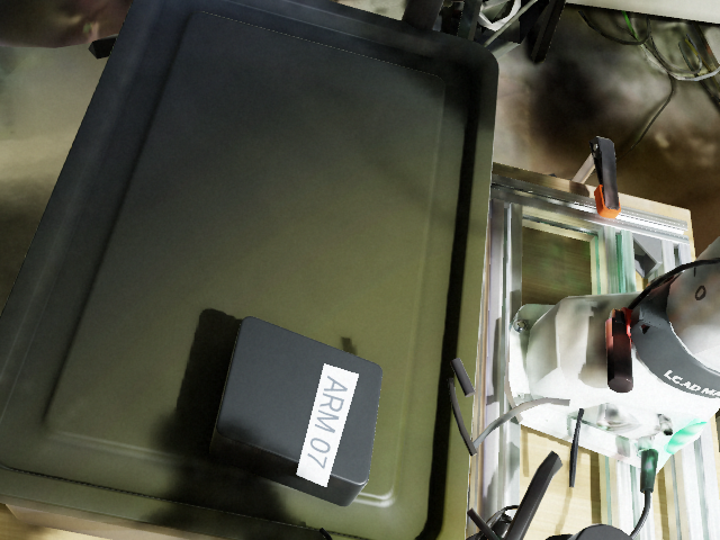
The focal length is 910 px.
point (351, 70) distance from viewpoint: 95.0 cm
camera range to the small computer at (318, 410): 68.1 cm
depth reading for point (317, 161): 87.5 cm
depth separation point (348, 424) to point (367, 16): 29.9 cm
